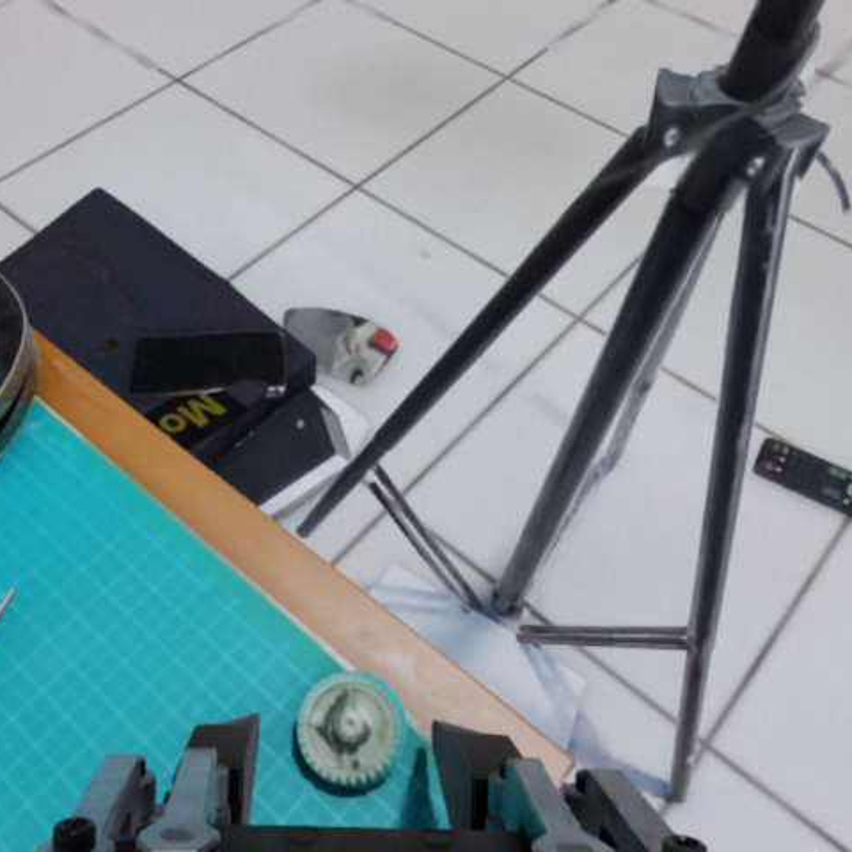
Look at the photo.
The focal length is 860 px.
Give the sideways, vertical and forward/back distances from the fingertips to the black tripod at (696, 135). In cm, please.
right: 13.6 centimetres / up: 19.2 centimetres / forward: 9.3 centimetres
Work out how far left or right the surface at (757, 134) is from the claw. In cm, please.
right: 15.2 centimetres
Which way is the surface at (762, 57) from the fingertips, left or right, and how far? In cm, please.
right: 14.8 centimetres
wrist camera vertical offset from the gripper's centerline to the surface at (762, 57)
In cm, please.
up: 21.0 centimetres
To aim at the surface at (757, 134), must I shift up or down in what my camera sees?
up
